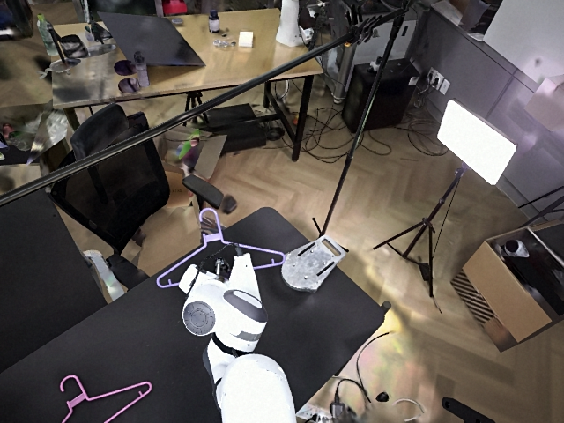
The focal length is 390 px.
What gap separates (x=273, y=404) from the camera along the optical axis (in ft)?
1.749

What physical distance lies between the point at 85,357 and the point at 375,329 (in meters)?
1.003

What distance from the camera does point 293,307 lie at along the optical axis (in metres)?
1.441

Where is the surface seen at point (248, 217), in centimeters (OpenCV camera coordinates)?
(-14.8, 2.5, 168.0)

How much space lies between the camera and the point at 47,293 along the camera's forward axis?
148.6 centimetres

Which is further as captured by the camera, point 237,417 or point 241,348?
point 241,348

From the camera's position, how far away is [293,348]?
4.416 feet

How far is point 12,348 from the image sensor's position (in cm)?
146.3

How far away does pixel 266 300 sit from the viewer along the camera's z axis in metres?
1.449

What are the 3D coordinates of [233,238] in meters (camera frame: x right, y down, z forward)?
(-0.204, 0.112, 1.606)

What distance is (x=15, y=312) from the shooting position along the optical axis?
1440 millimetres

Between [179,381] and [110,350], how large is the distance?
0.847 ft

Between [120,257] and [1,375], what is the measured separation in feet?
1.809

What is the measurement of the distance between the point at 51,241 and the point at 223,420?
1.207 m

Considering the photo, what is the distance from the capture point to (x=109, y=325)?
1.338 meters

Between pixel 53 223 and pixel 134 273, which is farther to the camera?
pixel 134 273

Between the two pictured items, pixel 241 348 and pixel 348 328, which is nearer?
pixel 241 348
